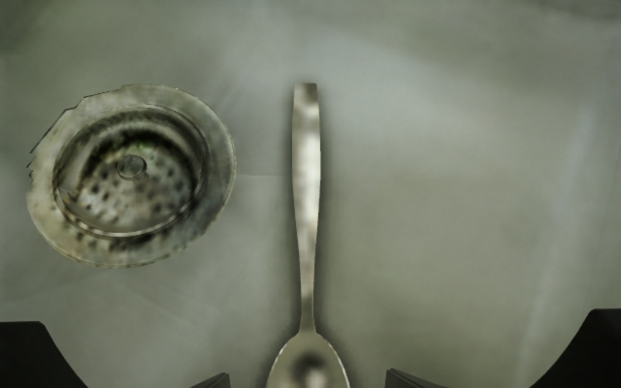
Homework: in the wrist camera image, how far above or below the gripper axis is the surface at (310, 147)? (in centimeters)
Estimate: 4.4 cm up.
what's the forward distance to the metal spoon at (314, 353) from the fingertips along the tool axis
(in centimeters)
4.0 cm from the fingertips.
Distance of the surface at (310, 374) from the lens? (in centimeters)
Around 20.0 cm.
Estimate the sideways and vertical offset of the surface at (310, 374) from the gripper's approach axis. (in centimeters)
You'd move 0.2 cm right and 3.8 cm down.
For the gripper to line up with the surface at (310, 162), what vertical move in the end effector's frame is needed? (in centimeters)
It's 3.8 cm up.
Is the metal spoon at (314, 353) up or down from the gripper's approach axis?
Go down.
